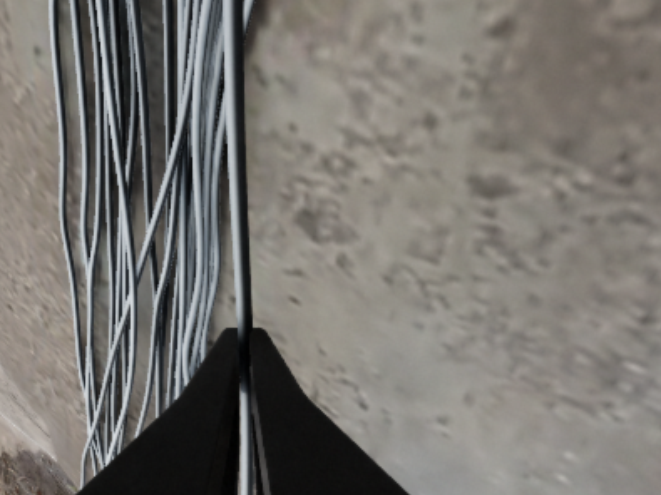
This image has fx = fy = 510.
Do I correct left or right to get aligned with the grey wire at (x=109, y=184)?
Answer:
Left
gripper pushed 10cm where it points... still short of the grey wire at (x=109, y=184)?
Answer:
Yes
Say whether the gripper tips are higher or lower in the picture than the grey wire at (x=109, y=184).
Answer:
Lower
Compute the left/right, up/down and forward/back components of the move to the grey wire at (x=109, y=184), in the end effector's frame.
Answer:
Left: 6.2cm, down: 1.5cm, forward: 12.8cm
